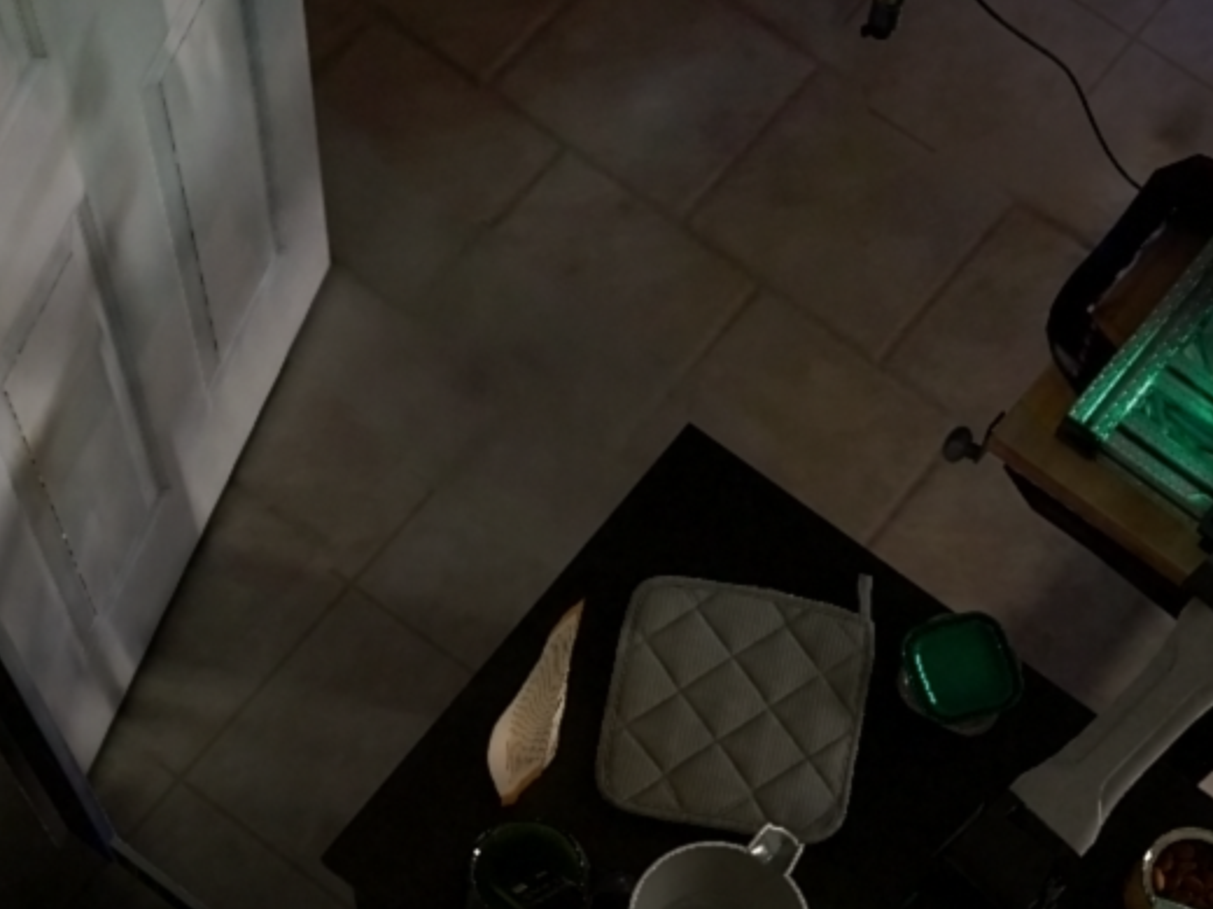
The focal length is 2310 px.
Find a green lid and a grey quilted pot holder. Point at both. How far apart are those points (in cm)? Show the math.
Green lid: at (964, 667), depth ≈ 190.7 cm
Grey quilted pot holder: at (707, 744), depth ≈ 189.5 cm
Gap in the image plane ≈ 22.2 cm
Depth gap = 190.7 - 189.5 = 1.2 cm
Distance = √(gap in the image plane² + depth gap²) = √(22.2² + 1.2²) = 22.2 cm
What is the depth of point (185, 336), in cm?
240.8
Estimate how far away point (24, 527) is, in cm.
214.5
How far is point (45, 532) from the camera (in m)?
2.227
